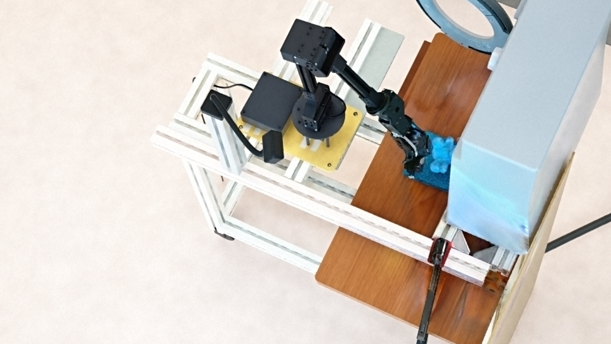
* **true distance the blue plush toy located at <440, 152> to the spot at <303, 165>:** 0.3 m.
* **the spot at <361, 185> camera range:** 2.7 m.
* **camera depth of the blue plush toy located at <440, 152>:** 2.7 m.
